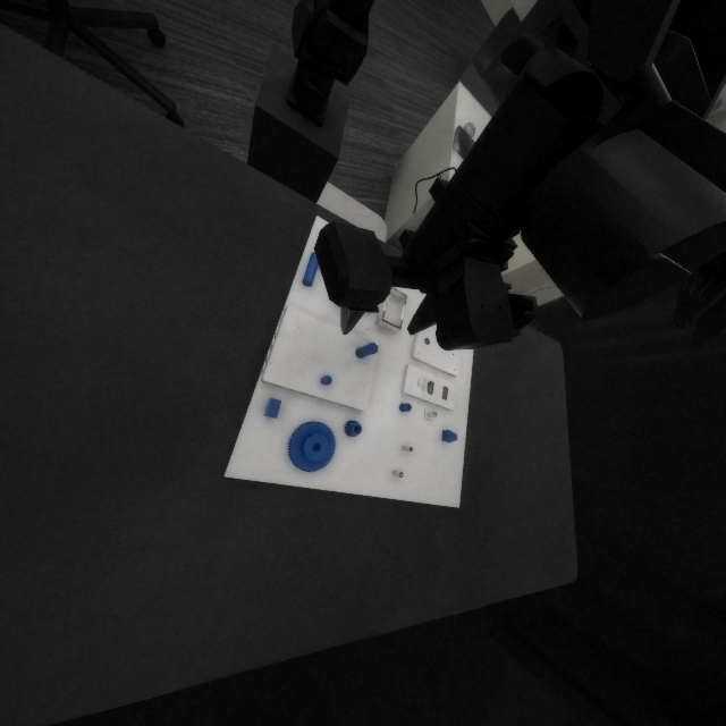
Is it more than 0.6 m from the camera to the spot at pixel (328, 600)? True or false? False
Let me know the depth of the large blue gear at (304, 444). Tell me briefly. The camera is 0.313 m from the large blue gear at (304, 444).
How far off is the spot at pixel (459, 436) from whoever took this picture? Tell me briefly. That's 0.478 m.
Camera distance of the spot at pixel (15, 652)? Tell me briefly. The camera is 0.201 m from the spot at pixel (15, 652).
